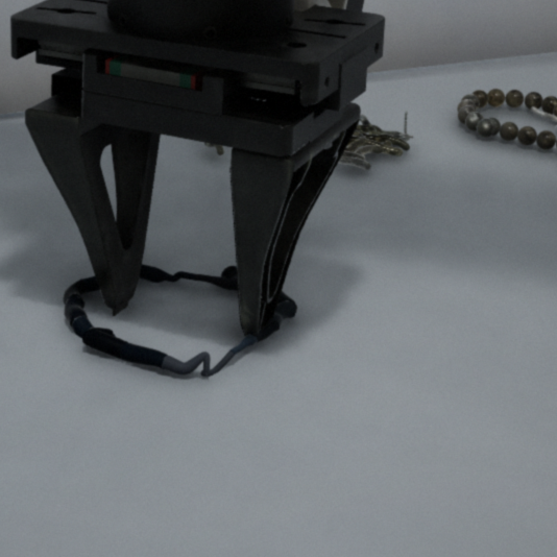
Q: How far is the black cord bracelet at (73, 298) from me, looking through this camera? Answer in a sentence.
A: It's about 638 millimeters away.
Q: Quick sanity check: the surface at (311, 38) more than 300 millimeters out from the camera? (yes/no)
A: yes
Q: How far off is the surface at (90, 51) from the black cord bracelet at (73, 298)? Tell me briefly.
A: Around 92 millimeters.
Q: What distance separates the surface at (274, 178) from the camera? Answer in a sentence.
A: That's 575 millimeters.
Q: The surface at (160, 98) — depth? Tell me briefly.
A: Around 578 millimeters.
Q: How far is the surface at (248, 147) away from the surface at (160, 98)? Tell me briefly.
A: About 31 millimeters, straight-line.
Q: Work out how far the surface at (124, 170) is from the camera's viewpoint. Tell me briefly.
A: About 645 millimeters from the camera.
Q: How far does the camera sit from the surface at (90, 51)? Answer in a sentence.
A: It's 585 millimeters away.
